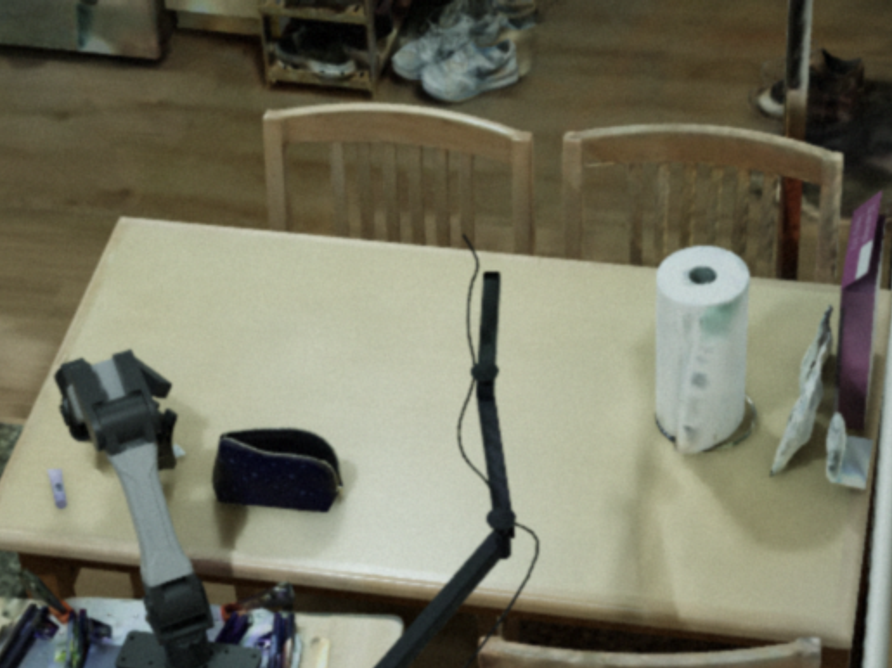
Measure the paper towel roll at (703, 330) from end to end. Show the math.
Physical span ≈ 31.6 cm
Edges: (703, 245), (703, 449)
Apparent span = 449 - 245 = 204 px
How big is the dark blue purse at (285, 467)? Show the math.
Physical span ≈ 19.0 cm
Edges: (214, 462), (340, 472)
Apparent span = √((340 - 214)² + (472 - 462)²) = 126 px
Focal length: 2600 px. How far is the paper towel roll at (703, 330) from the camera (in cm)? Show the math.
Depth = focal length × physical span / apparent span = 2600 × 31.6 / 204 = 402.7 cm
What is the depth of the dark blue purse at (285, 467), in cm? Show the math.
Depth = focal length × physical span / apparent span = 2600 × 19.0 / 126 = 392.1 cm
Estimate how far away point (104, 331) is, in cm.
422.6
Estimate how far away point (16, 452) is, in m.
4.03
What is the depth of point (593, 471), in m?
3.96
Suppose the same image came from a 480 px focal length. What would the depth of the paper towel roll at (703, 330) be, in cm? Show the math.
Depth = focal length × physical span / apparent span = 480 × 31.6 / 204 = 74.4 cm
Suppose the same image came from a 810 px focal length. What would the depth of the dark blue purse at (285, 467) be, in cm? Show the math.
Depth = focal length × physical span / apparent span = 810 × 19.0 / 126 = 122.1 cm
